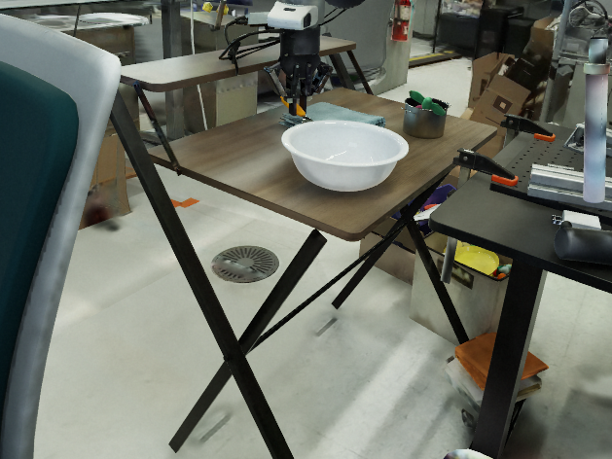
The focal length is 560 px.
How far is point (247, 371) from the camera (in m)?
0.973
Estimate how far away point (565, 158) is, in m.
1.018
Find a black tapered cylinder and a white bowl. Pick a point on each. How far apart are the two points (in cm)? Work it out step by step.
Black tapered cylinder: pixel (578, 248), depth ~ 67.5 cm
White bowl: pixel (356, 164), depth ~ 82.6 cm
Offset across the image ~ 29.0 cm
Depth offset = 82.6 - 67.5 = 15.1 cm
Total distance = sqrt(offset across the image**2 + depth offset**2) = sqrt(29.0**2 + 15.1**2) = 32.7 cm
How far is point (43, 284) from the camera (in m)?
0.389
